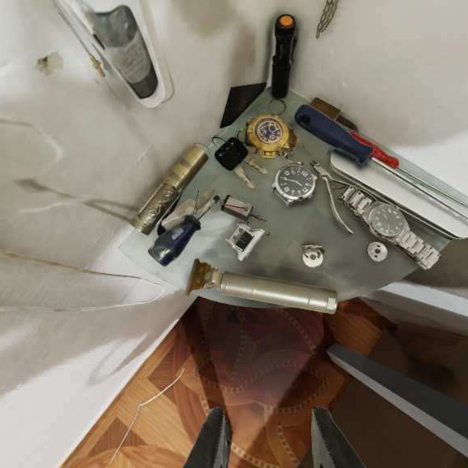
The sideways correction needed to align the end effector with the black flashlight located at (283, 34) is 1 in to the right.
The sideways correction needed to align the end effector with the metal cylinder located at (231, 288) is 1 in to the left.
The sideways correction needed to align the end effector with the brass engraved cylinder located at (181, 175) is 3 in to the left.
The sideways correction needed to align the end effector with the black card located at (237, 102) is 1 in to the left.
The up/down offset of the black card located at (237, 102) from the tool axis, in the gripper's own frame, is 6 in up.
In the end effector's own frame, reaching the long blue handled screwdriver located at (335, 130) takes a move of 3 in to the right, 4 in up and 9 in forward.
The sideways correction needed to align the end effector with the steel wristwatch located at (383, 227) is 5 in to the right.
